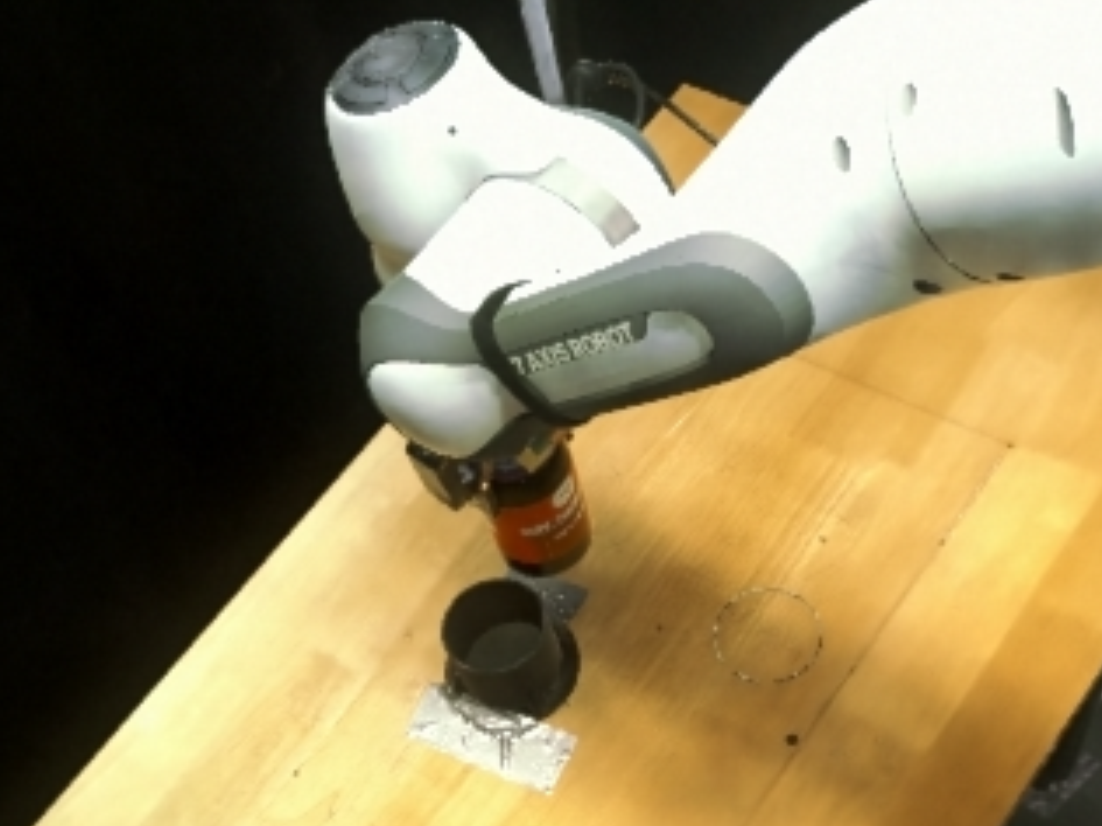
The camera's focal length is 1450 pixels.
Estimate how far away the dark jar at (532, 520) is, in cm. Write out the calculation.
Actual size ≈ 7.0 cm
Edge pixels: (493, 540), (583, 495)
Size in the image = √((583 − 493)² + (540 − 495)²) = 101 px
Distance = focal length × actual size ÷ size in the image = 1450 × 7.0 ÷ 101 = 100.5 cm
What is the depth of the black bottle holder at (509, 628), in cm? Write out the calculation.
Actual size ≈ 11.1 cm
Edge pixels: (441, 629), (580, 664)
Size in the image = √((580 − 441)² + (664 − 629)²) = 143 px
Distance = focal length × actual size ÷ size in the image = 1450 × 11.1 ÷ 143 = 112.6 cm
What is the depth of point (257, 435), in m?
1.578
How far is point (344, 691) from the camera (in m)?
1.133
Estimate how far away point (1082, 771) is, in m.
1.859
